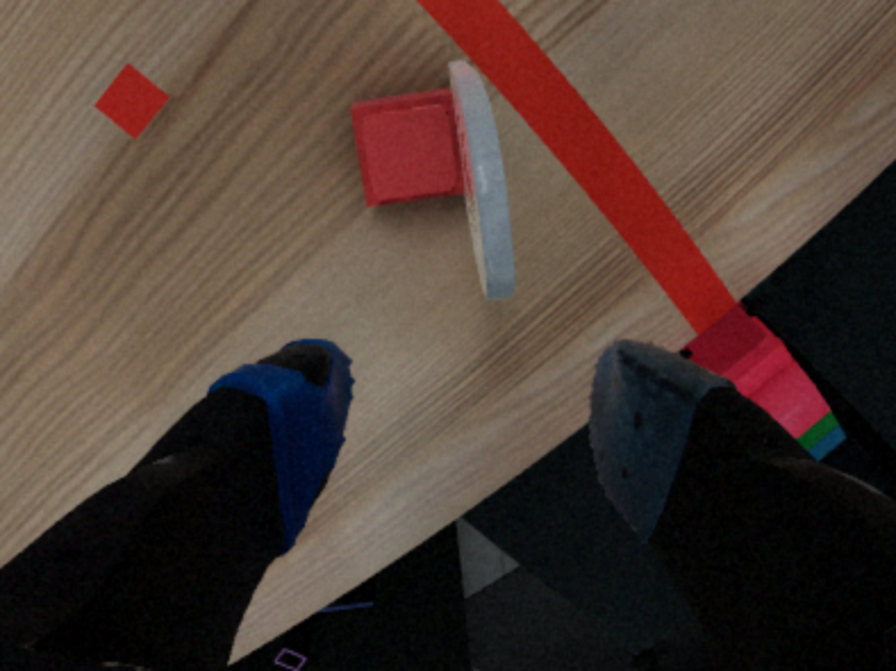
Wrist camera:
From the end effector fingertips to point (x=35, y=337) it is 211 mm.
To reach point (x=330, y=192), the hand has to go left.
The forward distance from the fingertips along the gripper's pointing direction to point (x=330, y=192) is 122 mm.
